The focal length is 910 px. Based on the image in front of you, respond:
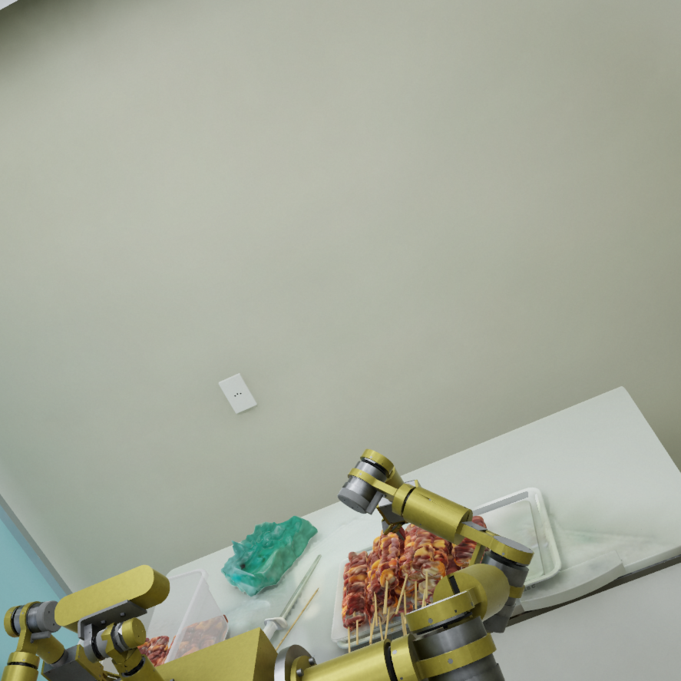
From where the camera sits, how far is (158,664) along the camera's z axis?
7.270 feet

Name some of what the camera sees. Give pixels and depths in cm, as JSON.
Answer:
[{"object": "green bag", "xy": [266, 557], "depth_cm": 236.5}, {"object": "tray", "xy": [548, 554], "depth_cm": 196.3}, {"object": "red meat skewer", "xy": [424, 540], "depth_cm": 200.5}, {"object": "sharpening steel", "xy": [283, 625], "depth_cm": 216.0}]

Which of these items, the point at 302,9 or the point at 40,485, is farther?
the point at 40,485

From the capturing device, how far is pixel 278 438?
284.8 cm

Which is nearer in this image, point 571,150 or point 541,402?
point 571,150

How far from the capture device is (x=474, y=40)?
94.42 inches

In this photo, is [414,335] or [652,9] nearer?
[652,9]

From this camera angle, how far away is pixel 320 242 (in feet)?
8.561

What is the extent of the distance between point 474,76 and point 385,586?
1351mm

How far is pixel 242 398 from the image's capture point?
9.140 feet

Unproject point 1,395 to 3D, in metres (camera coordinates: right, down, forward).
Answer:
(-1.043, 0.170, 2.803)

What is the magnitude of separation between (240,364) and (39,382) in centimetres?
62.0

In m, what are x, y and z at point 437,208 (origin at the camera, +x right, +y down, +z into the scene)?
(0.273, -0.373, 2.568)

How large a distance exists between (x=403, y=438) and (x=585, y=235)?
2.715 feet

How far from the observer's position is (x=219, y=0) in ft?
7.776

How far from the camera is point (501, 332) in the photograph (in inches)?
106.56

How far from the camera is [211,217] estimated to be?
2.585 m

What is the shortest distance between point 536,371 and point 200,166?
1.160 meters
